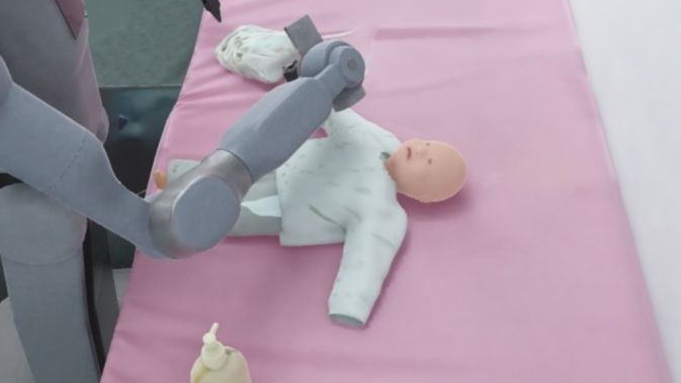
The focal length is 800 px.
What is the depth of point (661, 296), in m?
1.154
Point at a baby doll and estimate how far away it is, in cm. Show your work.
Position in the image: (418, 160)
Edge pixels: (396, 183), (460, 154)
Apparent span = sqrt((460 - 396)**2 + (183 - 154)**2) = 70 px
Actual span ~ 11.6 cm
Distance = focal length * actual span / apparent span = 800 * 11.6 / 70 = 132.6 cm
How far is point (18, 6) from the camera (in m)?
0.928
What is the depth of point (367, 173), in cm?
127.5
